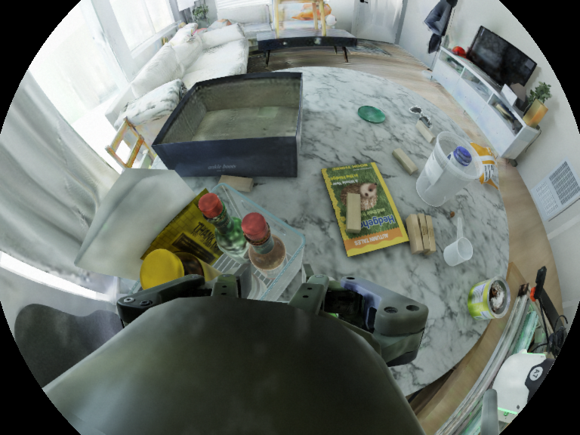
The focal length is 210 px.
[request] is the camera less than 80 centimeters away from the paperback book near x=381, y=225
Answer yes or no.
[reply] Yes
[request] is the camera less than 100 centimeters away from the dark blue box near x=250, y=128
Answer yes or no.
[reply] Yes
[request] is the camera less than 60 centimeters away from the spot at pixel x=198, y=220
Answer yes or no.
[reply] Yes
